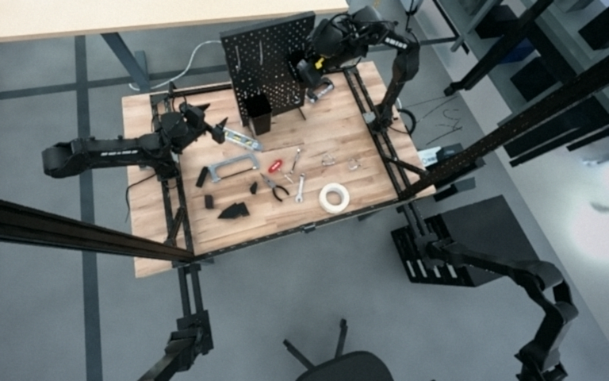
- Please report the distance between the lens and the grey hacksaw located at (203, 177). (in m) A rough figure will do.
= 0.9
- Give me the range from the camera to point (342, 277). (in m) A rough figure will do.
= 1.6
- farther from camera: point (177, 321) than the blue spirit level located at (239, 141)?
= No
